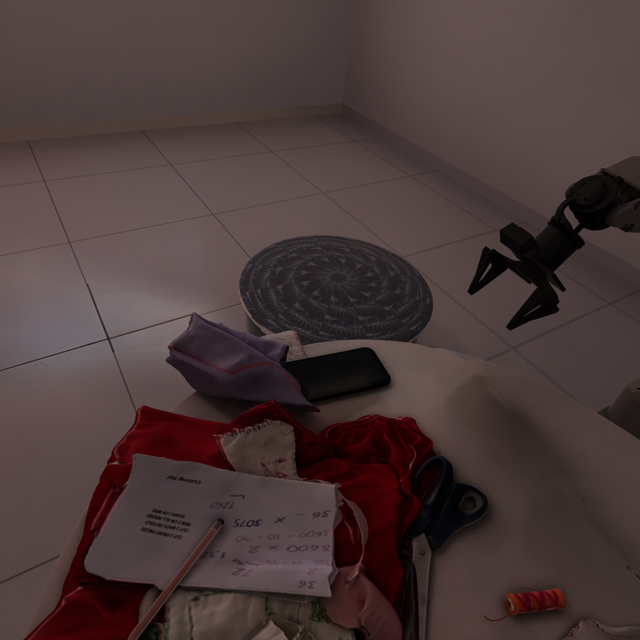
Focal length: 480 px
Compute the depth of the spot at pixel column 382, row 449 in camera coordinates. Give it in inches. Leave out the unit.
24.2
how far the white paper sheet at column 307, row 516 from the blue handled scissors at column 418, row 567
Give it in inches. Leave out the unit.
5.6
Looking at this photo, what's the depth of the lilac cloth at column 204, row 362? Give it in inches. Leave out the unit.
24.4
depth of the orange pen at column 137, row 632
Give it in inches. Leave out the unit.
15.2
